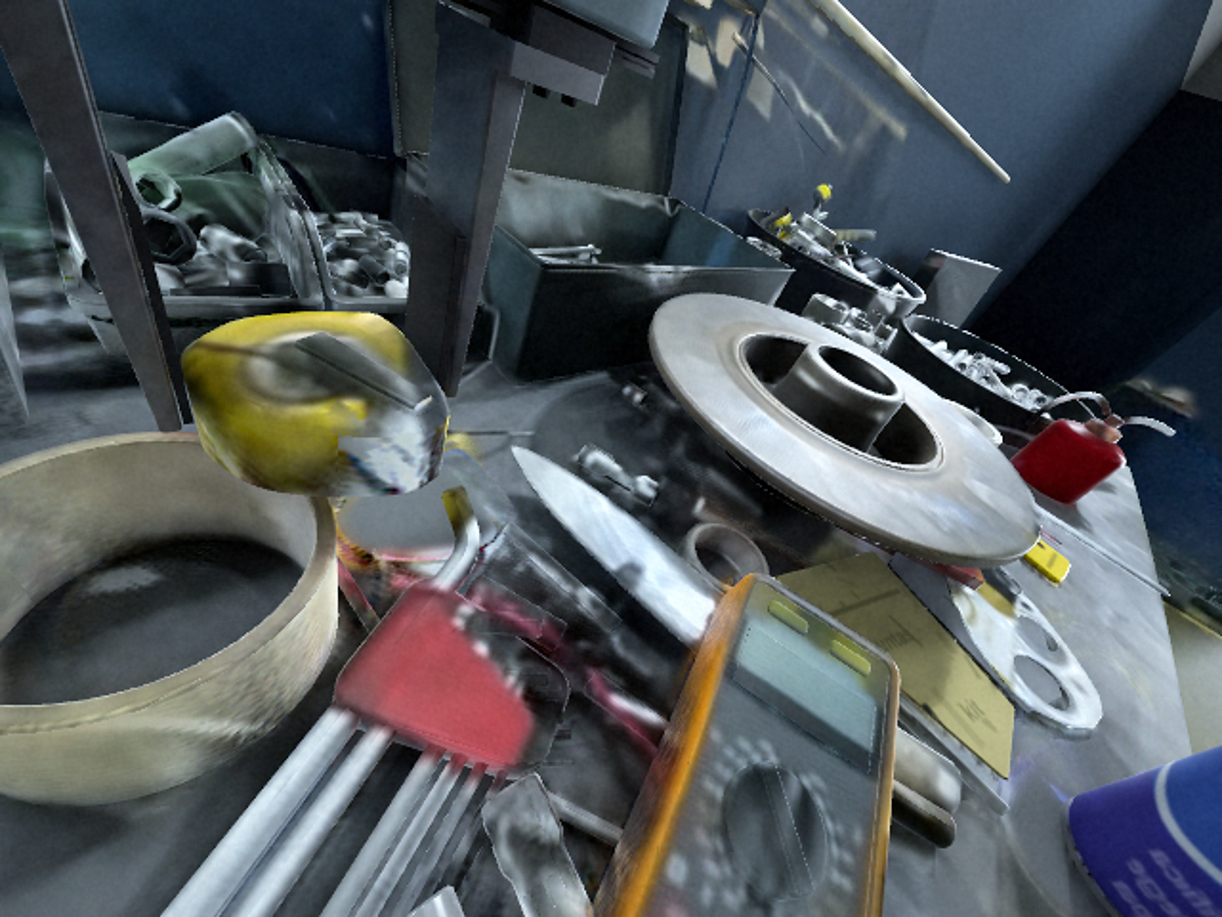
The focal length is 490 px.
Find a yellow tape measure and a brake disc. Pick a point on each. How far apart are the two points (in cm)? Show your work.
Yellow tape measure: pixel (247, 392), depth ≈ 12.2 cm
Brake disc: pixel (850, 449), depth ≈ 26.5 cm
Gap across the image ≈ 22.1 cm
Depth gap = 26.5 - 12.2 = 14.3 cm
Distance = sqrt(gap across the image^2 + depth gap^2) = sqrt(22.1^2 + 14.3^2) = 26.3 cm
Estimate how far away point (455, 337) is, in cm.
14.6
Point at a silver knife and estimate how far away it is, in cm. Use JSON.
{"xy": [661, 591], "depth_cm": 21.8}
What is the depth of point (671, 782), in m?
0.141
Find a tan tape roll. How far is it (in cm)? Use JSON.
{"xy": [165, 726], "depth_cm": 11.1}
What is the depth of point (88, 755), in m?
0.106
